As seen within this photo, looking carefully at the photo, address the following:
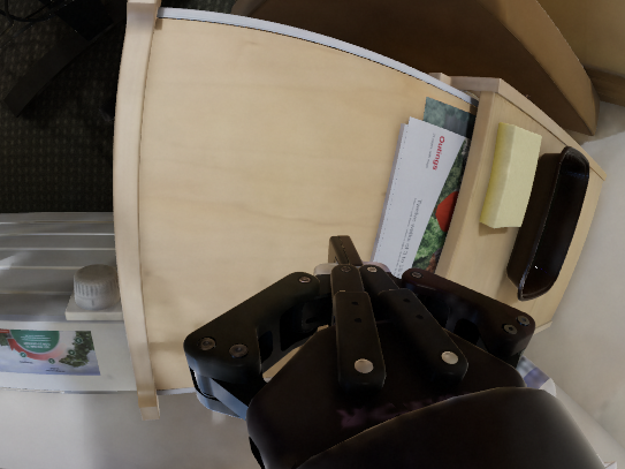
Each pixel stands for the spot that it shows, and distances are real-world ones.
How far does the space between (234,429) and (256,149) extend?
0.35 meters

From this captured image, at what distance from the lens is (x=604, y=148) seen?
0.51m

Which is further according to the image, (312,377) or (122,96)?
(122,96)

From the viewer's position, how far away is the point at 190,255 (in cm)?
24.0

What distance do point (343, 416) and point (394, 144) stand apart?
263 millimetres

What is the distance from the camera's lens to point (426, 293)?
119 millimetres

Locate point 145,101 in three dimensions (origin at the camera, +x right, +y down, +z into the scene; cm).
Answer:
(-11.2, -9.4, 18.5)

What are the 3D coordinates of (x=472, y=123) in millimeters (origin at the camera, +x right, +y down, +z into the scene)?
(182, -129, 319)

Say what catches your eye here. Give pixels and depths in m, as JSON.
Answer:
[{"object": "black tray", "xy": [542, 222], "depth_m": 0.319}, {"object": "knob", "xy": [94, 288], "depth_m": 0.302}, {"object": "yellow sponge", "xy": [511, 165], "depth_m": 0.280}, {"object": "sticker", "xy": [38, 356], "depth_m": 0.276}]

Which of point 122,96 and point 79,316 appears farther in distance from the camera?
point 79,316

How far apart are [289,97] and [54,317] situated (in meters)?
0.36

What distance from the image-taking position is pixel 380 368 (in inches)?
2.86

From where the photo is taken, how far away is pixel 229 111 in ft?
0.70

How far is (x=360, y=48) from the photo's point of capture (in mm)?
237

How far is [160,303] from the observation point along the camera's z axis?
0.24m

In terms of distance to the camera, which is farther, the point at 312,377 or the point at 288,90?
the point at 288,90

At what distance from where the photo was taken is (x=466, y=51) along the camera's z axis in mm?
422

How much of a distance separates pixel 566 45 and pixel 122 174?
0.67m
